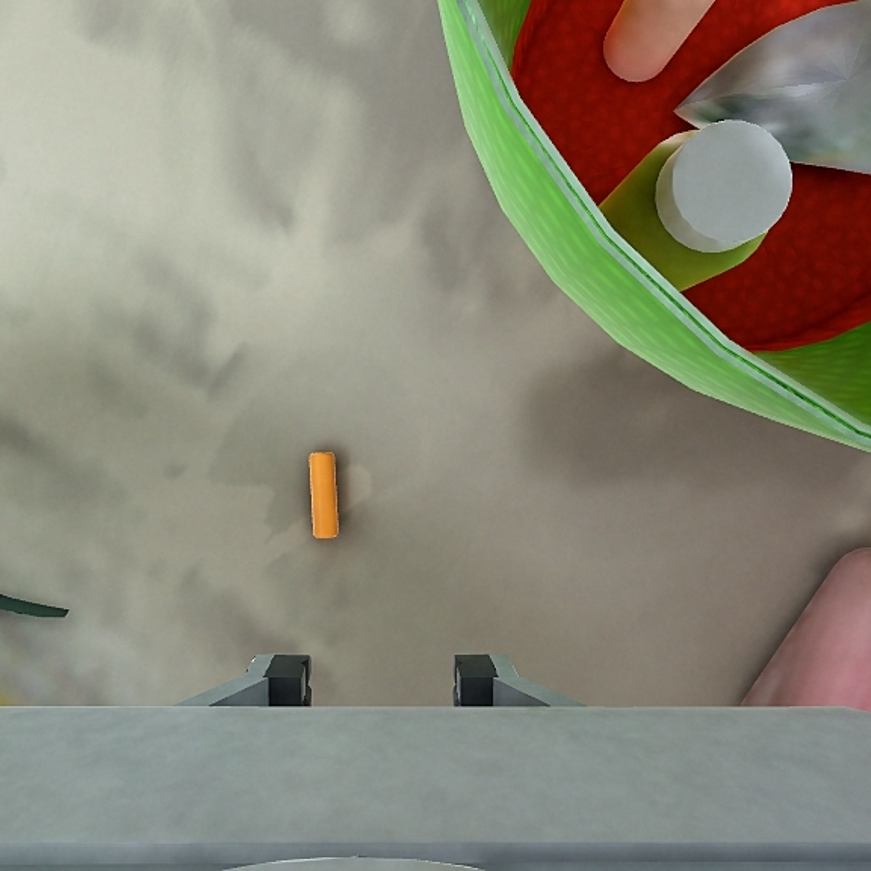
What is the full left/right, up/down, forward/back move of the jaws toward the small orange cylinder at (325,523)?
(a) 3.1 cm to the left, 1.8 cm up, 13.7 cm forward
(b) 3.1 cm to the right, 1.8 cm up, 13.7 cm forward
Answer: a
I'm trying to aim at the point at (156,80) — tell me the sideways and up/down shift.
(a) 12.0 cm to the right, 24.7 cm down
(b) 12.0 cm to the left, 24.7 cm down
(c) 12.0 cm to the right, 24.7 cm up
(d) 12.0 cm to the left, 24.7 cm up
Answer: d
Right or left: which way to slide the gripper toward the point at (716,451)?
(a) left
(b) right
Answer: b
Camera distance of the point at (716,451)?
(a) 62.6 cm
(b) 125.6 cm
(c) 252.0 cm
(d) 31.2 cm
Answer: d
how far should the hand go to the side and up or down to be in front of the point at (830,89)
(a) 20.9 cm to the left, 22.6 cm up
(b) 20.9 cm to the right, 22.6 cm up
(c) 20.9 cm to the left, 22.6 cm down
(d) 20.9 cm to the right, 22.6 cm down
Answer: b
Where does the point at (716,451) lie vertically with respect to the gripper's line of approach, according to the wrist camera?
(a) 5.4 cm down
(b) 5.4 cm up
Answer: b
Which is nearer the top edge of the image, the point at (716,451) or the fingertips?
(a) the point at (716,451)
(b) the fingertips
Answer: a
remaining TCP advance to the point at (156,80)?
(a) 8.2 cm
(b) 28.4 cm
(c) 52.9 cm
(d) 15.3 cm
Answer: d
